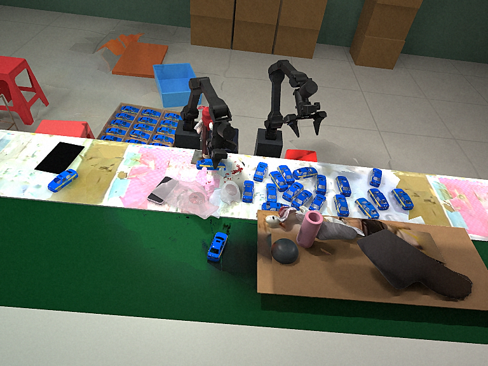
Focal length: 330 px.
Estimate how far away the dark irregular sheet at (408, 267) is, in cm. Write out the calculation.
Actual size ≈ 40.8 cm
Endpoints: (362, 238), (458, 299)
Size in pixels = √((458 − 362)² + (299 − 238)²) = 114 px
Distance = focal length × actual size ÷ size in pixels = 330 × 40.8 ÷ 114 = 118.1 cm
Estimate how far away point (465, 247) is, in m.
1.386
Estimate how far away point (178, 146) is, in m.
1.872
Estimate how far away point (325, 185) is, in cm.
159.2
